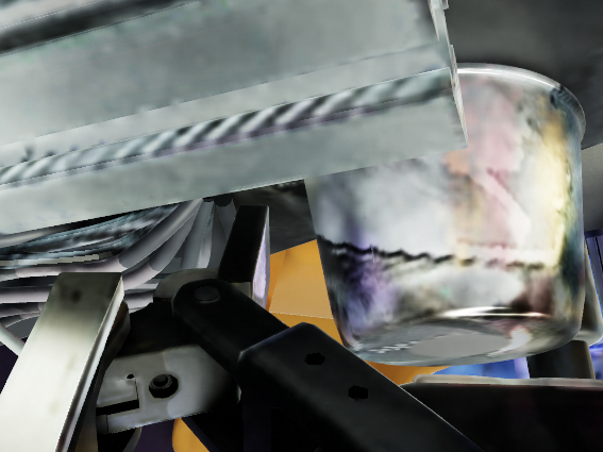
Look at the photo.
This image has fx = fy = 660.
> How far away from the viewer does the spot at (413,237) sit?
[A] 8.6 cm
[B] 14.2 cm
B
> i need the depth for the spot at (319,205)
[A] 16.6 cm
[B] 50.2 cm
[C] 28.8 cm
A
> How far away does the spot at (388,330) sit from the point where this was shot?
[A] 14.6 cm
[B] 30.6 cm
A
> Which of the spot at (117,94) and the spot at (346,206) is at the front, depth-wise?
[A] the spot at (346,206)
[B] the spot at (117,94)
B
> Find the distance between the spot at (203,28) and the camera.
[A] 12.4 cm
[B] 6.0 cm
B
